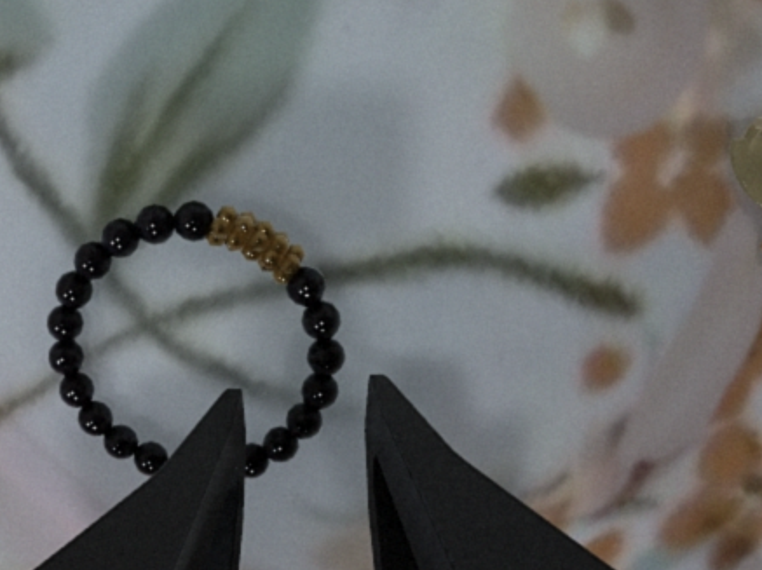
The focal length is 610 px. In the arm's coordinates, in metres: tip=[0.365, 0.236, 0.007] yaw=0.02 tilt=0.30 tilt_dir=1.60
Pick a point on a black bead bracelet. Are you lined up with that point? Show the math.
Black bead bracelet: pixel (269, 258)
Spot straight below the gripper: (304, 385)
Gap right in the picture ≈ -0.007 m
Gap up in the picture ≈ 0.027 m
Picture right, in the arm's axes = (cos(yaw), sin(yaw)) = (cos(0.02), sin(0.02)) = (1.000, 0.020)
Picture up, in the arm's axes = (-sin(yaw), cos(yaw)) = (-0.020, 1.000)
Move = gap right * picture right + gap up * picture up = -0.007 * (1.000, 0.020) + 0.027 * (-0.020, 1.000) = (-0.008, 0.027) m
Target = tip + move = (0.365, 0.236) + (-0.008, 0.027) = (0.357, 0.263) m
Length of the move = sqrt((-0.008)^2 + 0.027^2) = 0.028 m
Lined up (within 0.02 m)? 0.028 >= 0.02, so no
